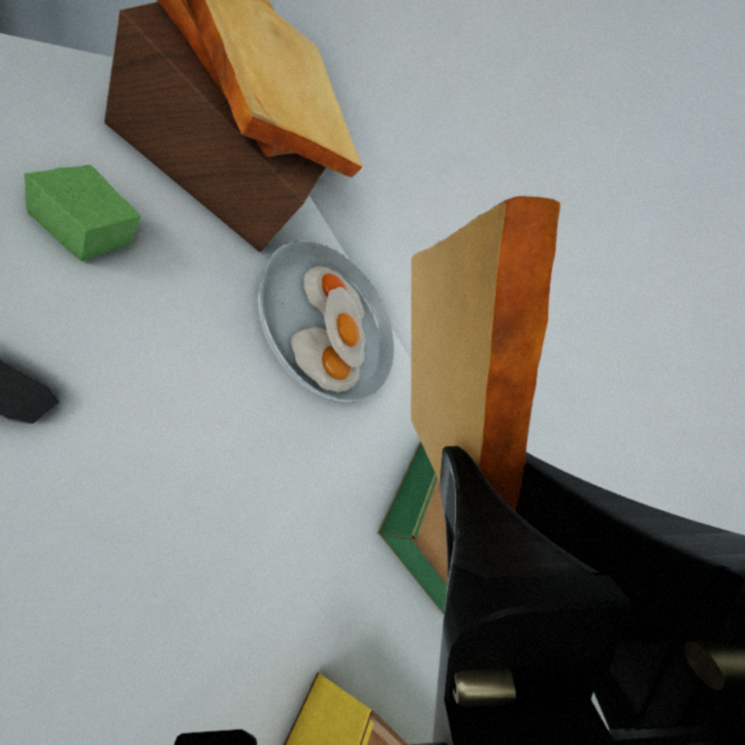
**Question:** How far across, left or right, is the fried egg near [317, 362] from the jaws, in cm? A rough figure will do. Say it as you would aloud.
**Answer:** Nine centimetres to the left.

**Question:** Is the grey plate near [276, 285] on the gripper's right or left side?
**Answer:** Left.

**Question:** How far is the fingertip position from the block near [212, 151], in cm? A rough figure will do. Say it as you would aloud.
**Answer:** Twenty-eight centimetres.

